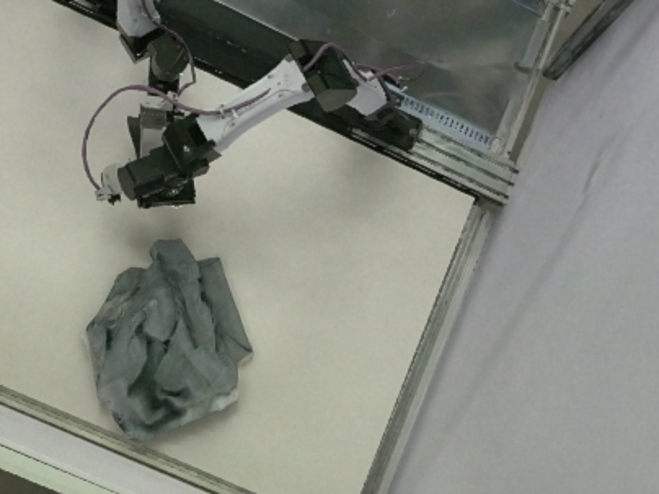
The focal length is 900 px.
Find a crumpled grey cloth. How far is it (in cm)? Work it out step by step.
Location: (155, 348)
Edge pixels: (137, 267), (191, 420)
Span in the image = √((191 - 137)² + (420 - 267)²) = 162 px
Real span ≈ 31.0 cm
Distance = focal length × real span / span in the image = 900 × 31.0 / 162 = 172.2 cm
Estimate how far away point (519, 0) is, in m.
1.92
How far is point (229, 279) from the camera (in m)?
1.71
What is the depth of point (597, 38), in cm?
171.4
